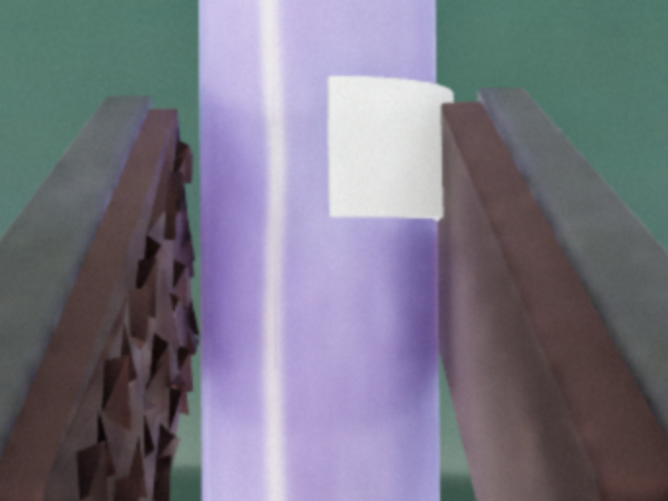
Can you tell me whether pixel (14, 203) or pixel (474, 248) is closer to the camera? I'd say pixel (474, 248).
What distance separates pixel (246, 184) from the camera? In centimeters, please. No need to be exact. Looks like 9 cm.
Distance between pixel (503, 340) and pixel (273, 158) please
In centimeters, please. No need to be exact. Close to 3 cm.
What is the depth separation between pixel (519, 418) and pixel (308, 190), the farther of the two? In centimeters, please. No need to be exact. 3 cm.
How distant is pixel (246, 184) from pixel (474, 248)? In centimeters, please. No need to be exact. Around 2 cm, point to point.
